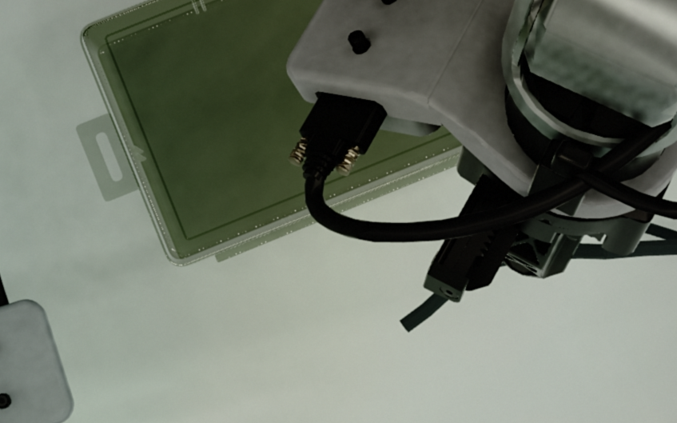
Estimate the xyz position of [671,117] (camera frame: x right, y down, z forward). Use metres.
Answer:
(0.088, -0.025, 0.494)

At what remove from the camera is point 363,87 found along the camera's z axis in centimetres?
56.1

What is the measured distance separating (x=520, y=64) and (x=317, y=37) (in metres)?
0.087

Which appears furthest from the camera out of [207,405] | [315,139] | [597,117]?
[207,405]

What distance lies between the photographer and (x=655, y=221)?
0.882 m

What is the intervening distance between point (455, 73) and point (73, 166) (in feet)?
1.186

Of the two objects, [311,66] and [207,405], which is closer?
[311,66]

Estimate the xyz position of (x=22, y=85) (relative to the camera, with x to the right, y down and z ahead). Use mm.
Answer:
(-148, -59, 882)

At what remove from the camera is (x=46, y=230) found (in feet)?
2.877

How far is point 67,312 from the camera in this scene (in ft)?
2.869

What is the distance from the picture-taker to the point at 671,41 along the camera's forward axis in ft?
1.545

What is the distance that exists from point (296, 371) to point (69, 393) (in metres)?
0.180

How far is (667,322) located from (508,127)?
351mm

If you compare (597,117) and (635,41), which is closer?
(635,41)

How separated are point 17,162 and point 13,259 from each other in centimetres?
4.5

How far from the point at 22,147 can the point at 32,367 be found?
0.632 feet

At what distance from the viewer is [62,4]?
885mm

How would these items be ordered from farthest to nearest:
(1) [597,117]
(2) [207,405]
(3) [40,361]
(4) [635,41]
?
(2) [207,405]
(3) [40,361]
(1) [597,117]
(4) [635,41]

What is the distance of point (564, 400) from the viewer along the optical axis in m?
0.875

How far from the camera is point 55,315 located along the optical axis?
0.874 meters

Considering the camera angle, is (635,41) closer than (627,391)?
Yes

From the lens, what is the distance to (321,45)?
577 mm

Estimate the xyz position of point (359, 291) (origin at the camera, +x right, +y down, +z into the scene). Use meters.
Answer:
(0.010, 0.037, 0.877)
